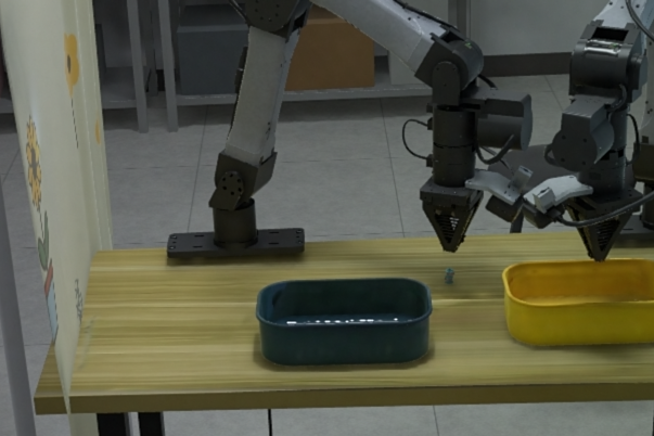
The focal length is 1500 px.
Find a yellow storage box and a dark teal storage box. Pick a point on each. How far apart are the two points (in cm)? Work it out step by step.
Yellow storage box: pixel (614, 290), depth ≈ 198.8 cm
Dark teal storage box: pixel (399, 312), depth ≈ 196.6 cm
Offset in the image plane ≈ 28.8 cm
Depth offset = 198.8 − 196.6 = 2.2 cm
Distance = √(offset in the image plane² + depth offset²) = √(28.8² + 2.2²) = 28.9 cm
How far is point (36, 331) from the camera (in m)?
3.673
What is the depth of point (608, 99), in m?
1.779
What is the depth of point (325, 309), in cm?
196.8
